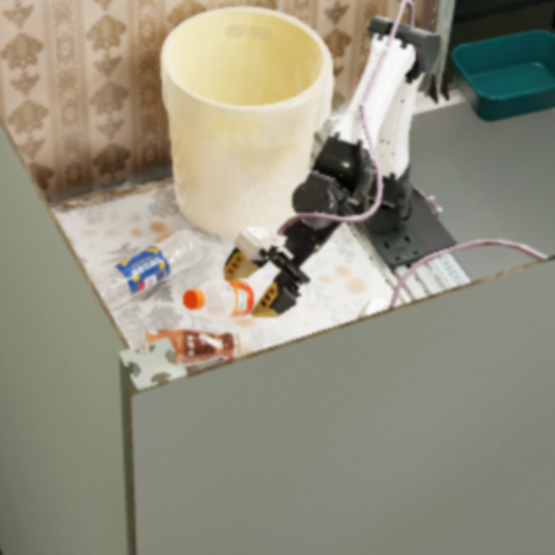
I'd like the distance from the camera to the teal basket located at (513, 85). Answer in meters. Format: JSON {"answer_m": 2.93}
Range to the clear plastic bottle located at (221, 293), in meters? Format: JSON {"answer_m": 2.17}
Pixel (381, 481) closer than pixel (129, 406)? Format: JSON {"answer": false}
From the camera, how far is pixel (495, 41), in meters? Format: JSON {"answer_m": 2.91}
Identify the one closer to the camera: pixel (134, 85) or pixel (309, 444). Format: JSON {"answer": "pixel (309, 444)"}
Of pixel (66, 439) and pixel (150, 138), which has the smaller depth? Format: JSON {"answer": "pixel (66, 439)"}
